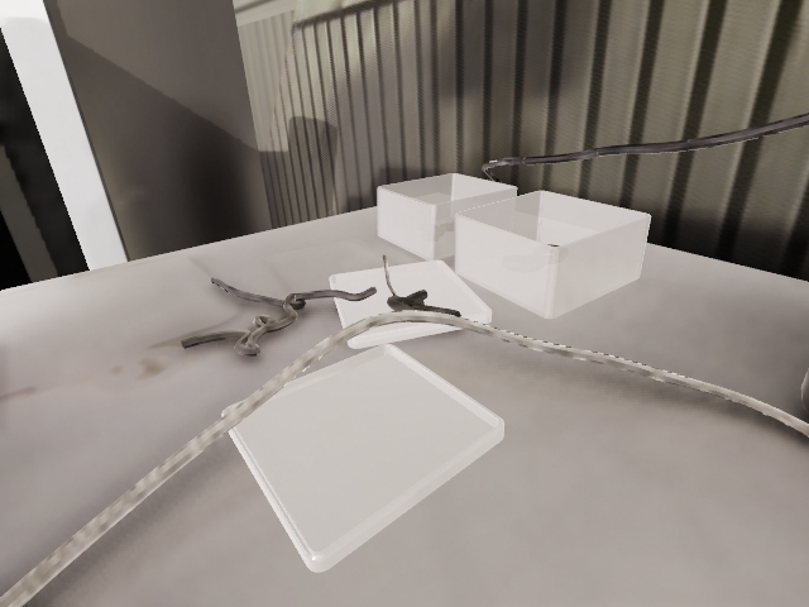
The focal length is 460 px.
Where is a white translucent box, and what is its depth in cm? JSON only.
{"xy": [496, 249], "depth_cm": 17.7}
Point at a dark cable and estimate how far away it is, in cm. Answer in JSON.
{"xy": [689, 144], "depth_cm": 13.9}
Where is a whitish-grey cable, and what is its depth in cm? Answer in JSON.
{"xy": [135, 495], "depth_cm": 8.5}
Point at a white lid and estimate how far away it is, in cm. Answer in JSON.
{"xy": [348, 472], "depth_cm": 10.3}
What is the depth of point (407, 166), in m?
0.397
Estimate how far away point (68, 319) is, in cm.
18.3
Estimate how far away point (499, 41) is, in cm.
28.6
